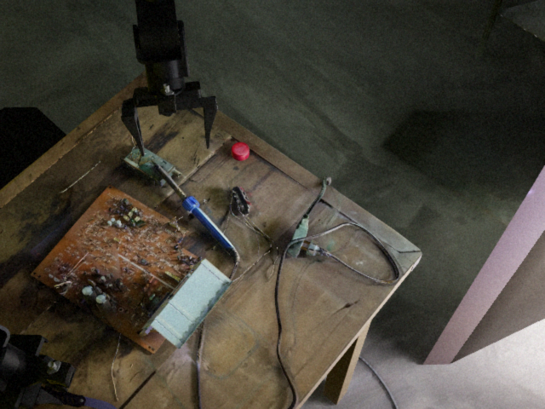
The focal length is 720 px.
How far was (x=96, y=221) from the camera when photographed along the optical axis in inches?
46.56

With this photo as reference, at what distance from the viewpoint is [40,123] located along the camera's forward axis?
1.947 meters

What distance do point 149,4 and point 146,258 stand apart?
0.390m

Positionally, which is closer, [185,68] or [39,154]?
[185,68]

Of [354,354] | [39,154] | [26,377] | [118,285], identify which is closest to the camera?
[26,377]

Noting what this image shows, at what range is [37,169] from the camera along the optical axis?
4.071 ft

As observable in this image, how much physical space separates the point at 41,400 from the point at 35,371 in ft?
0.167

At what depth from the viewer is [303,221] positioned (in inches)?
45.87

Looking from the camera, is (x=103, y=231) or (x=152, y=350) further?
(x=103, y=231)

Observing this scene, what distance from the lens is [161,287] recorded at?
112.7 centimetres

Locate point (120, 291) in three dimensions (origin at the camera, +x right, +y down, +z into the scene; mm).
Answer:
(-236, 135, 1121)

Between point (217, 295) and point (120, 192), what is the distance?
28.9cm

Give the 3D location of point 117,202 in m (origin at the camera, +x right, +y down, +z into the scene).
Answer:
(-0.258, -0.004, 1.203)

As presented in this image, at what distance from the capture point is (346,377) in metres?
1.629

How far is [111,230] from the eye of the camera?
3.856ft

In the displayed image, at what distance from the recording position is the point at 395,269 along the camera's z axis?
1.148 m

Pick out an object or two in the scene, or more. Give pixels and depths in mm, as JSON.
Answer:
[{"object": "small electrical plug", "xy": [312, 250], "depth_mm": 1144}, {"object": "green extension socket", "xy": [300, 229], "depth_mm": 1155}, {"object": "power cord", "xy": [366, 231], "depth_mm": 1173}, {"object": "circuit board", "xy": [123, 257], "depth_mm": 1151}, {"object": "blue soldering iron", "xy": [187, 204], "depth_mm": 1179}]

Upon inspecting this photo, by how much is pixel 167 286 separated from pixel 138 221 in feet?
0.406
